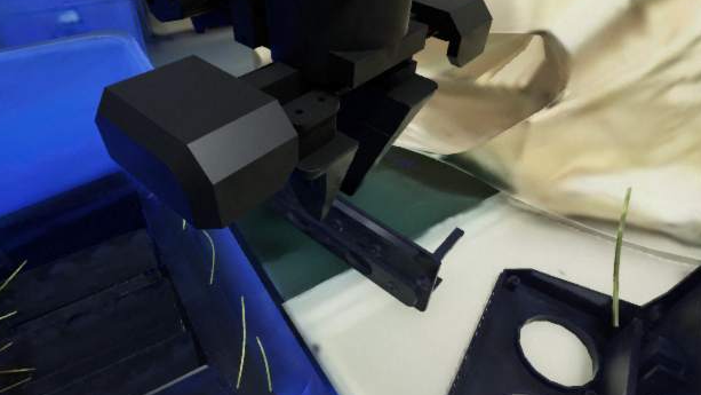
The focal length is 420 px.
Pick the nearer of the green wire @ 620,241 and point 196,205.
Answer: Point 196,205
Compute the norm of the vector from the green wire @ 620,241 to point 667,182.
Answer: 68 millimetres
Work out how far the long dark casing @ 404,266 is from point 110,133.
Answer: 154 millimetres
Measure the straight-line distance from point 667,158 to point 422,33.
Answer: 193 millimetres
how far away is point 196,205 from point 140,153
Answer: 25 millimetres
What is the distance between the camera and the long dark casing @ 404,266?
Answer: 231 millimetres
